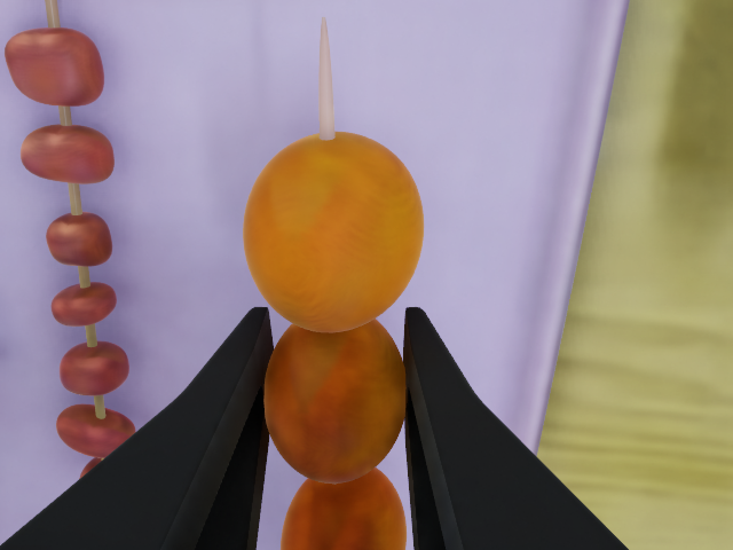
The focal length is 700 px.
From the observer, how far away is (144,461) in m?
0.084

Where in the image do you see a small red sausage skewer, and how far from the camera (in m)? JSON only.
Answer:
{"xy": [47, 53], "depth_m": 0.141}

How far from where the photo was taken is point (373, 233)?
0.333 feet

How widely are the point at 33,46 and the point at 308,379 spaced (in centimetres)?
8.9

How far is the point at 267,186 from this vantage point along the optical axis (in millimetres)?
104

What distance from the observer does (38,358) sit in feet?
0.610

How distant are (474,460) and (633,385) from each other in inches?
5.05

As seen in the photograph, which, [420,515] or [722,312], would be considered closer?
[420,515]

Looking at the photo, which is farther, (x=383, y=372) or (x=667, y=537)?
(x=667, y=537)

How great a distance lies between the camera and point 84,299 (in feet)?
0.537

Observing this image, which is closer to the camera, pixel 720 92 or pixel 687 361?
pixel 720 92

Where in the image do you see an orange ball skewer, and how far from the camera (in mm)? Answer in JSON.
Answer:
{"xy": [309, 240], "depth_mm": 99}

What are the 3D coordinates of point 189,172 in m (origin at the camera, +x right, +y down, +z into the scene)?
(-0.042, -0.024, 0.166)

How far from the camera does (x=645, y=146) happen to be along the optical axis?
0.169 metres

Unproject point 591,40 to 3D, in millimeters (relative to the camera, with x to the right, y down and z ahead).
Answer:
(49, -51, 151)

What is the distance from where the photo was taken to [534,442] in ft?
0.616

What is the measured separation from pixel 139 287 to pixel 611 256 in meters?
0.121

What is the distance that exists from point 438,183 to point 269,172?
2.75 inches

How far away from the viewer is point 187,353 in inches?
7.31
